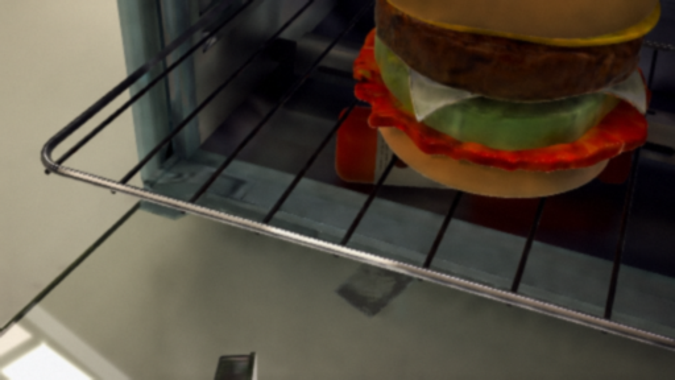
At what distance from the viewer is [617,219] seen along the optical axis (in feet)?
0.97

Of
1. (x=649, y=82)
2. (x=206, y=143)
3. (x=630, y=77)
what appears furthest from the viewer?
(x=206, y=143)

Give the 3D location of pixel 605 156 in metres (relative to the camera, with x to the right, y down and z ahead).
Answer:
(0.063, -0.008, 0.185)

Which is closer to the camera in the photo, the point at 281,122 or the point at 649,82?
the point at 649,82

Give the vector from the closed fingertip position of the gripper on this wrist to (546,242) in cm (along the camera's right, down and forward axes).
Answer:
(4.8, -2.0, 11.2)

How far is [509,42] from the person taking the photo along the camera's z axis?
6.85 inches

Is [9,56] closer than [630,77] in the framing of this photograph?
No

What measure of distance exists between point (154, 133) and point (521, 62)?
155mm

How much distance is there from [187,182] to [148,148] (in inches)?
0.86

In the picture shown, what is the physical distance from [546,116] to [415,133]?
0.099 ft

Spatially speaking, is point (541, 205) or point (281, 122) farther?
point (281, 122)

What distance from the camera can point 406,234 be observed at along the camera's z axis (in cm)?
26.6

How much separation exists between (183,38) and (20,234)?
0.395 feet

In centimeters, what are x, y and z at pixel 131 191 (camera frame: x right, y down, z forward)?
(-5.1, 0.0, 19.5)

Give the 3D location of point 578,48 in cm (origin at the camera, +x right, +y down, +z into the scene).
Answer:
(5.3, -3.1, 17.4)

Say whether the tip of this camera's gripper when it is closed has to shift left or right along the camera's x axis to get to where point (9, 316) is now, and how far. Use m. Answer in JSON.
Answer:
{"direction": "left", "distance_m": 0.145}

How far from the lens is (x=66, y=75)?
1.393ft

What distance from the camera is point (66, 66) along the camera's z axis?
0.43 meters

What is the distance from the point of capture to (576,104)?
0.601 feet

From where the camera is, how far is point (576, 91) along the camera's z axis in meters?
0.18

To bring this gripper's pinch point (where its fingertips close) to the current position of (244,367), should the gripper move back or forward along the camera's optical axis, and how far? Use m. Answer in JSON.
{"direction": "back", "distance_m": 0.023}

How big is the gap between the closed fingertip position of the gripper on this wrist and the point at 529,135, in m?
0.06

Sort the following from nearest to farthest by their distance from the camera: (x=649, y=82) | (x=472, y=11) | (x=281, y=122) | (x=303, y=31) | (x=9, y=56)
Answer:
(x=472, y=11)
(x=649, y=82)
(x=281, y=122)
(x=303, y=31)
(x=9, y=56)

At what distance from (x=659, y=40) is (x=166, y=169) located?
8.95 inches

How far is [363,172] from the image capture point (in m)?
0.29

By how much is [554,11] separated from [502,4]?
0.01 metres

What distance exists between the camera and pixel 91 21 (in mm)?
477
